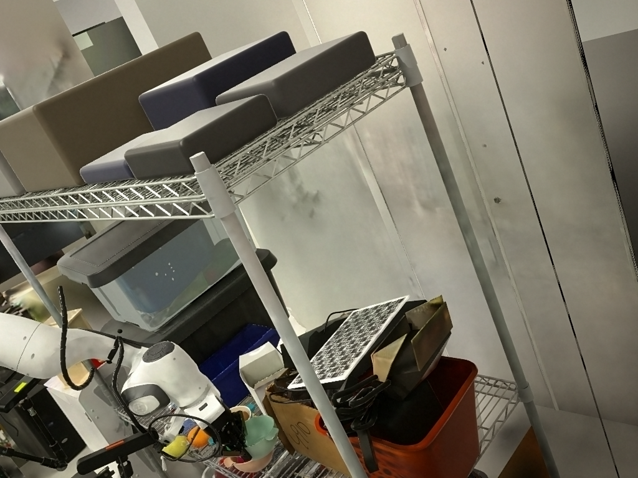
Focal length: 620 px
how far behind the checkerboard calibration board at 358,323, depth-wise, is the point at 269,241? Answer in a sentence.
Answer: The point at 269,241 is more remote from the camera than the checkerboard calibration board at 358,323 by 1.58 m.
How far from the camera would you say the mint green pot at 262,427 is? Answer in a sentence.
Answer: The range from the camera to the mint green pot at 262,427 is 1.56 m.
farther from camera: the point at 433,240 or the point at 20,388? Answer in a sentence.
Answer: Ranking the point at 433,240 and the point at 20,388 by depth, the farther comes out as the point at 433,240.
is the point at 349,200 further away than 4 m from cam
Answer: No.
